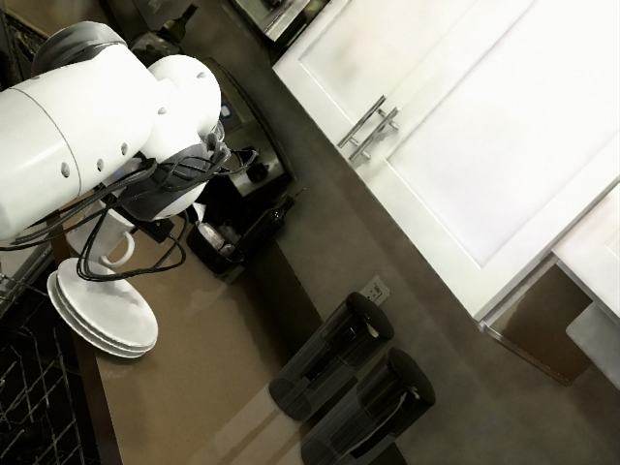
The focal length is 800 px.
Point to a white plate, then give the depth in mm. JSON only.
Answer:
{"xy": [122, 316], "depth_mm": 1360}

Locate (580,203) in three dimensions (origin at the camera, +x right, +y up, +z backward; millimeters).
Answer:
(393, 41, -1168)

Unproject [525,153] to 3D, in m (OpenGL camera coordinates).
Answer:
(0.345, 0.126, -1.287)

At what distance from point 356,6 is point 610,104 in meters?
0.721

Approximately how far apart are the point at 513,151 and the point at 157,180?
0.715 m

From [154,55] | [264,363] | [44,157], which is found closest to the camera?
[44,157]

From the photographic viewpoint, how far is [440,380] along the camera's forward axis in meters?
1.592

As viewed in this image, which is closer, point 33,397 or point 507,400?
point 507,400

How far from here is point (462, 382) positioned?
61.25 inches

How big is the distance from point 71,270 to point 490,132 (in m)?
0.741

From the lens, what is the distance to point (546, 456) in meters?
1.381

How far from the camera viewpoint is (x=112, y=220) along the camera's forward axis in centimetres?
143.1

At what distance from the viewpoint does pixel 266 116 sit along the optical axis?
2.395 meters

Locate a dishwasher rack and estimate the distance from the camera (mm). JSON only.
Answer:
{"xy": [44, 436], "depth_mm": 1436}

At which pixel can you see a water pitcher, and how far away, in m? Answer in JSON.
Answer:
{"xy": [335, 361], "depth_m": 1.566}

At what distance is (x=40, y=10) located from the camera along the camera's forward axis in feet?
8.723

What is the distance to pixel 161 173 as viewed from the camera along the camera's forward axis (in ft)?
2.595

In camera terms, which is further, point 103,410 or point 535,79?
point 535,79

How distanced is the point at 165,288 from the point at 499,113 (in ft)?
2.480

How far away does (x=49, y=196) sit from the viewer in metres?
0.666
